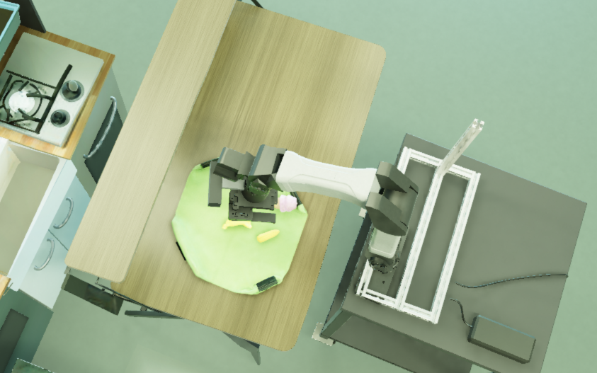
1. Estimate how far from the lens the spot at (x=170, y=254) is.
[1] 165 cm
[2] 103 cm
[1]
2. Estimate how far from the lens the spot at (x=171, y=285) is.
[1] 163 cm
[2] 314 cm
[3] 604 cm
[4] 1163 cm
[1]
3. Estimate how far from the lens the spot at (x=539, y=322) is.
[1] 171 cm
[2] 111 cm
[1]
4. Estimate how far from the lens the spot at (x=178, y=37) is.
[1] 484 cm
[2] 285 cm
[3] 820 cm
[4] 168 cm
[4]
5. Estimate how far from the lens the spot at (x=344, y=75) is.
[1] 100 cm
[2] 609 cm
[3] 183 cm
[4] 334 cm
[3]
